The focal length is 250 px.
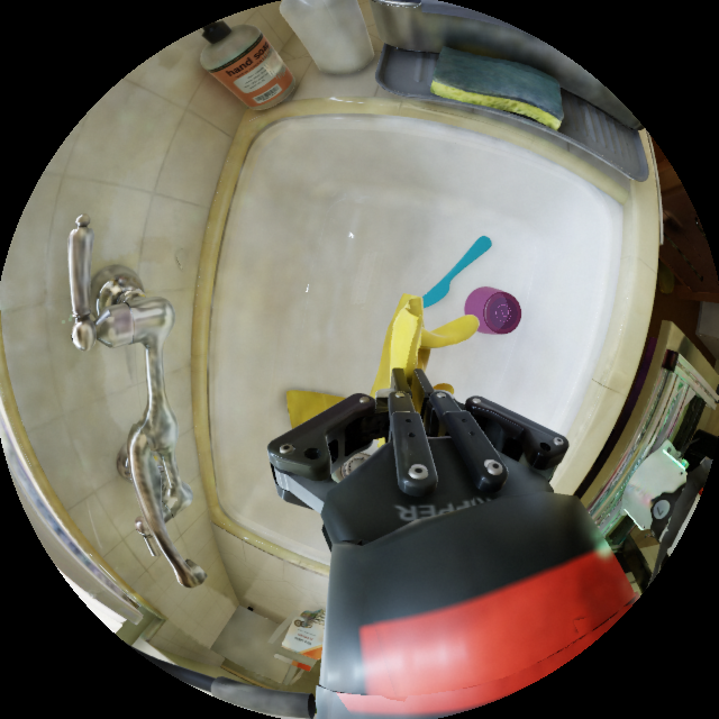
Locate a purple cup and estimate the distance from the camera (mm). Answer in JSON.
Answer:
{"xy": [485, 305], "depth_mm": 293}

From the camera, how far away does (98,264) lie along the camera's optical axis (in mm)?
132

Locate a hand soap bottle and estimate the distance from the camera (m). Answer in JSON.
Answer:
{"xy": [269, 89], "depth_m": 0.160}

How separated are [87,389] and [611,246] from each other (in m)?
0.60

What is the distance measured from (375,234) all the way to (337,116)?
0.20m

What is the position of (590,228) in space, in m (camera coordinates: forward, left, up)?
(0.199, -0.299, 0.170)

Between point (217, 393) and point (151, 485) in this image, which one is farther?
point (217, 393)

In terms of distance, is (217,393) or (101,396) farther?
(217,393)

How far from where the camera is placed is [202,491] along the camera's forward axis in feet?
1.25

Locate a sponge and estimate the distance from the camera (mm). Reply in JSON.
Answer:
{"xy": [444, 87], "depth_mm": 110}

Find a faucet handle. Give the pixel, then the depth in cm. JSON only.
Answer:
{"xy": [83, 343], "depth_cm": 8.6}

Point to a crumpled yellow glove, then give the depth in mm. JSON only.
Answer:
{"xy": [409, 339], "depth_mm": 165}

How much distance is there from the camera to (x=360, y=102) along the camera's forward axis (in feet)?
0.60

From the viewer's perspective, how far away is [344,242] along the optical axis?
39.1 centimetres

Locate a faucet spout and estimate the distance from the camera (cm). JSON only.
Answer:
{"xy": [151, 481], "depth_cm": 14.2}

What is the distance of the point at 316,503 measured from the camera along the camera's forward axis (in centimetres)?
7.5

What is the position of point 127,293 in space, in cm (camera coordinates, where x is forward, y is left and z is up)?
(14.3, 19.3, 5.5)

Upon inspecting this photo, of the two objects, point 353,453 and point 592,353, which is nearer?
point 353,453

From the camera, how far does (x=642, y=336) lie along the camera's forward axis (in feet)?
0.52

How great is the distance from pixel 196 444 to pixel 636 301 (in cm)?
64.6

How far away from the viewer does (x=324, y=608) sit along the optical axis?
42.5 centimetres

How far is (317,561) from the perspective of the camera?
1.275ft

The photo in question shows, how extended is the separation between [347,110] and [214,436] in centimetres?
51.2
